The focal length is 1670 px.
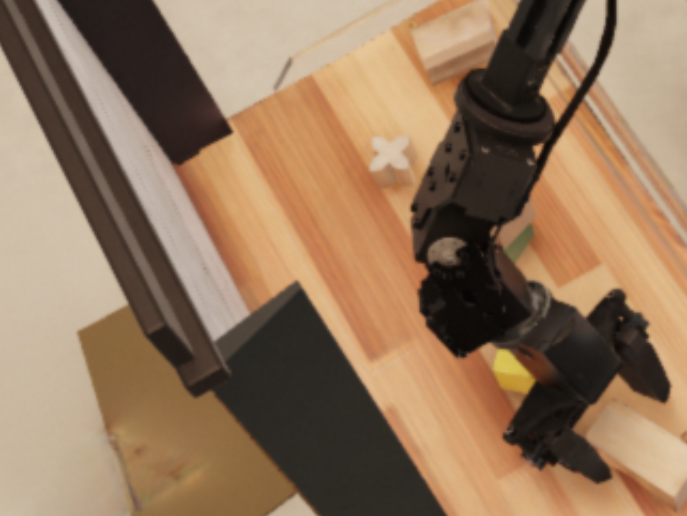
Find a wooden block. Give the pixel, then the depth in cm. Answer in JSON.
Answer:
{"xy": [613, 431], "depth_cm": 90.9}

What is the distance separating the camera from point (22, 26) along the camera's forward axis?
67.2 centimetres

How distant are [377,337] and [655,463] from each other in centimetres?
19.3

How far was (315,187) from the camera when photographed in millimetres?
1055

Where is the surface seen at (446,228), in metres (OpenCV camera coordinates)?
(0.048, -0.014, 0.783)

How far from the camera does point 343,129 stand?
1.07 m

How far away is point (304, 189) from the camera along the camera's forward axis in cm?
105.6

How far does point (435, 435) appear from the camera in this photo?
96.5 centimetres

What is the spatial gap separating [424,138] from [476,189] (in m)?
0.31

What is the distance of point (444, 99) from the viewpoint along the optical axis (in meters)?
1.06

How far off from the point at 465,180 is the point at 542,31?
76 millimetres

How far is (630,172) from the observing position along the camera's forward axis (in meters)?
1.01

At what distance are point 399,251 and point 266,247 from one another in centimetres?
8.5

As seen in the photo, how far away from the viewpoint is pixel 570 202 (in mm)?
1007

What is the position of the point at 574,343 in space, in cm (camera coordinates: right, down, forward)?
(11.4, 4.2, 81.6)
